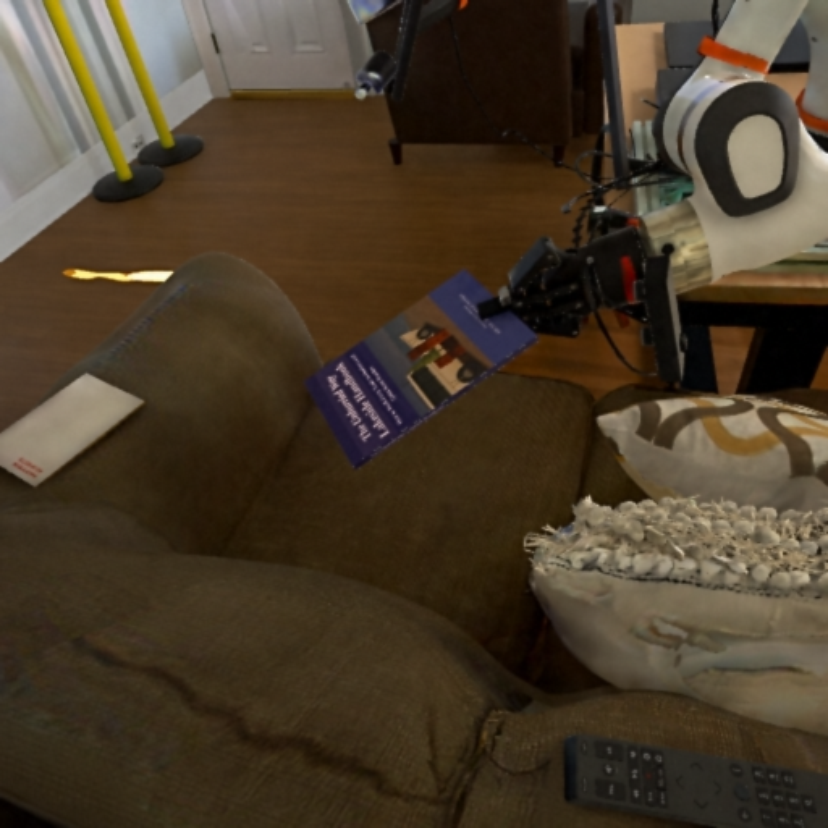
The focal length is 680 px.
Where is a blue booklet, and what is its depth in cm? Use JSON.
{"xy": [464, 346], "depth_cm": 71.7}
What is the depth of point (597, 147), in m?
1.483
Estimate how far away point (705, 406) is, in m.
0.800
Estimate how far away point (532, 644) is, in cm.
95.7
